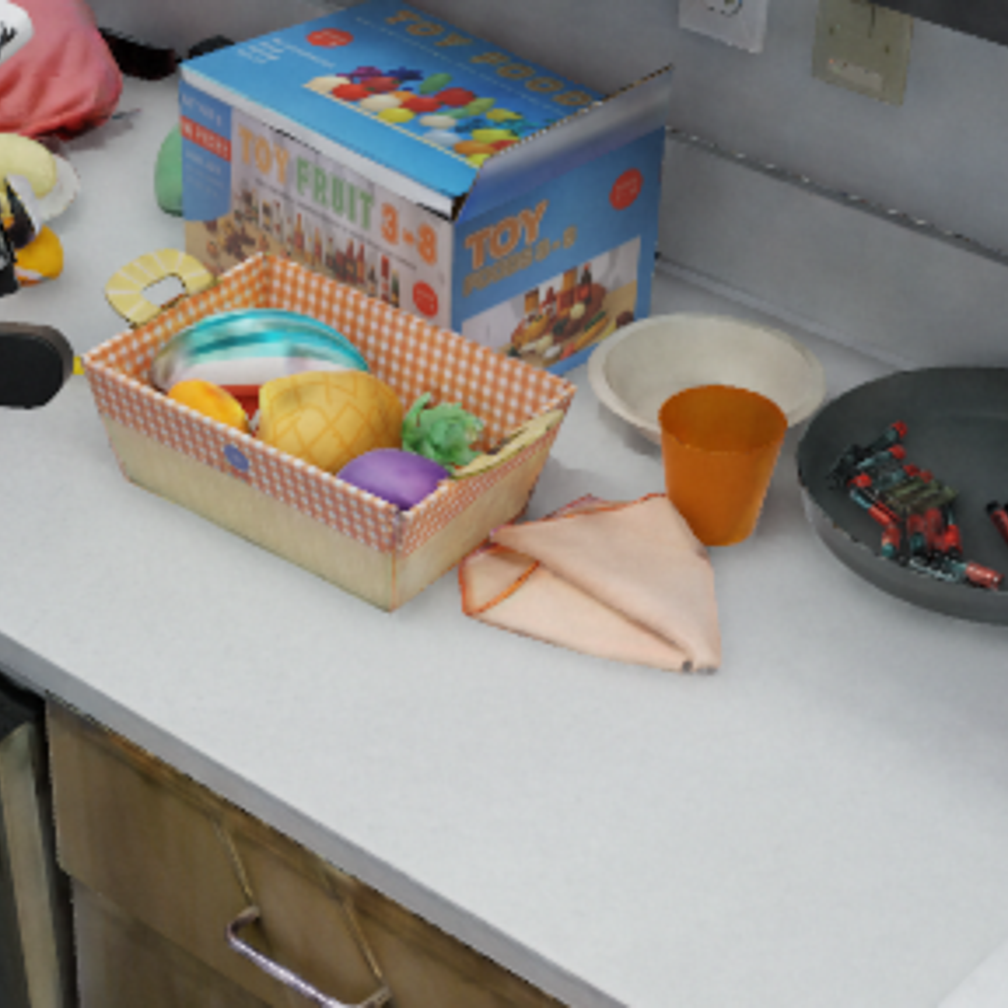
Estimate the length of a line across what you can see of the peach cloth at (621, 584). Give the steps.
Real span ≈ 15.7 cm
Endpoints: (459, 584), (713, 584)
Span in pixels = 713 - 459 = 254 px
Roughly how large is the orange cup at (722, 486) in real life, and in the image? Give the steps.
Real span ≈ 10.3 cm
Endpoints: (722, 385), (722, 545)
Span in pixels = 545 - 385 = 160 px
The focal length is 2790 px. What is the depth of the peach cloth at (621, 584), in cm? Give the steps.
Depth = focal length × real span / span in pixels = 2790 × 15.7 / 254 = 172.5 cm
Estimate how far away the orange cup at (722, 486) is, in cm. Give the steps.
Depth = focal length × real span / span in pixels = 2790 × 10.3 / 160 = 179.6 cm
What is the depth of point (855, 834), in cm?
154.9
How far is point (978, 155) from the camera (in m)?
1.841
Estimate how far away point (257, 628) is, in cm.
171.6
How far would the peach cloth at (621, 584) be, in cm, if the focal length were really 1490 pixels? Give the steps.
Depth = focal length × real span / span in pixels = 1490 × 15.7 / 254 = 92.1 cm
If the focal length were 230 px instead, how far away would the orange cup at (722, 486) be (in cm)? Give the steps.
Depth = focal length × real span / span in pixels = 230 × 10.3 / 160 = 14.8 cm
